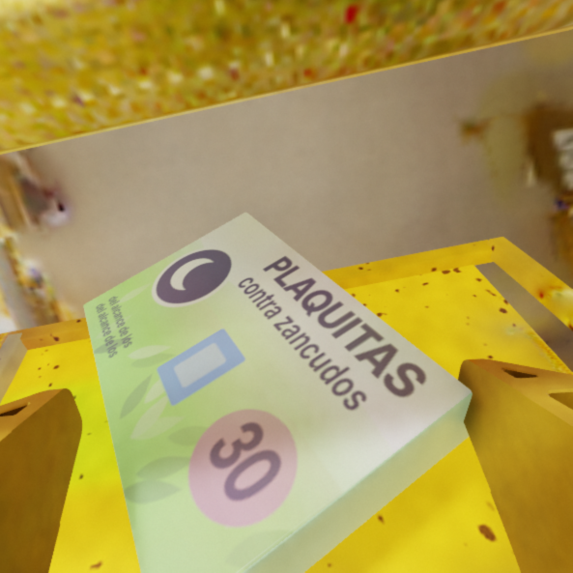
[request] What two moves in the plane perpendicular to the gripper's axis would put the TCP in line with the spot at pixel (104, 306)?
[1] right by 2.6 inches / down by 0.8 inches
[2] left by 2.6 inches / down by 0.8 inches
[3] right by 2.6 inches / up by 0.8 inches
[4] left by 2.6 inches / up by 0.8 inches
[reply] 2
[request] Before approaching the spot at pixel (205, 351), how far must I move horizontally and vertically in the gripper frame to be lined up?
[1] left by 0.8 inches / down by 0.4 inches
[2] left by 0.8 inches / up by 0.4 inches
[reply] 1
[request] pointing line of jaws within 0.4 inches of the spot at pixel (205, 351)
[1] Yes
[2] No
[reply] 2
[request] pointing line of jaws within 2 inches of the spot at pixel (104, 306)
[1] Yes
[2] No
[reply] 2
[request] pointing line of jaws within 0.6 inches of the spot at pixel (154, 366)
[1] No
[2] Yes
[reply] 1
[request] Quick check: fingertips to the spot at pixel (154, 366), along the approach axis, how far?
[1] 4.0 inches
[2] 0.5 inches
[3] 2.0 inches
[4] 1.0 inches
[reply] 4
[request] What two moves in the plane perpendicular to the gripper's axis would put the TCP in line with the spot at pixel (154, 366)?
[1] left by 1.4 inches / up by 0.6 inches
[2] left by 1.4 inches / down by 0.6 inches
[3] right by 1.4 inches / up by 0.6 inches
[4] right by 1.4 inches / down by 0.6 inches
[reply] 2
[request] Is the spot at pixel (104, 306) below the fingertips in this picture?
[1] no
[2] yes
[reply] 1
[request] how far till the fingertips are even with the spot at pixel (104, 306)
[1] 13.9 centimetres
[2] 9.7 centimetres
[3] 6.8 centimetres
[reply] 3
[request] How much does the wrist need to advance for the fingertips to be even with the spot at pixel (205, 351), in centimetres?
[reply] 2.6 centimetres
